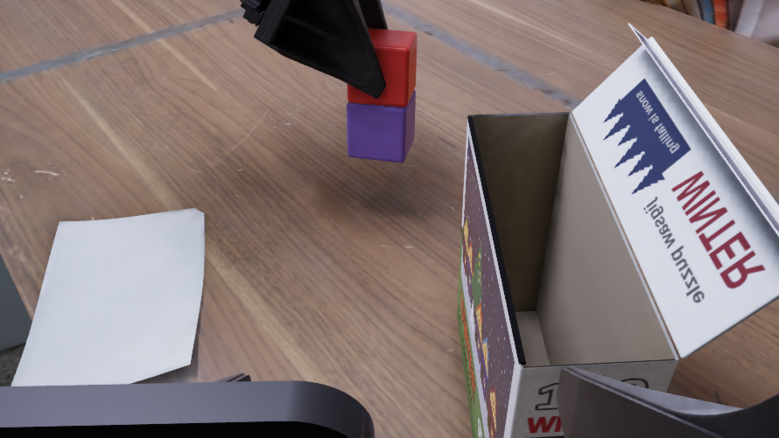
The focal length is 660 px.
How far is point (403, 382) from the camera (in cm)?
38.4
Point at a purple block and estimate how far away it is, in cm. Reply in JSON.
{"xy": [364, 121], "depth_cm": 45.0}
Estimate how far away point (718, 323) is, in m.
0.21
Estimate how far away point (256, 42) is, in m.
0.72
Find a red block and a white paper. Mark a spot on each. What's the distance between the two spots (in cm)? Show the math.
Red block: pixel (386, 42), depth ≈ 43.2 cm
White paper: pixel (115, 299), depth ≈ 42.9 cm
Difference in the image plane ≈ 24.3 cm
Depth difference = 43.2 − 42.9 = 0.3 cm
Total distance = √(difference in the image plane² + depth difference²) = √(24.3² + 0.3²) = 24.3 cm
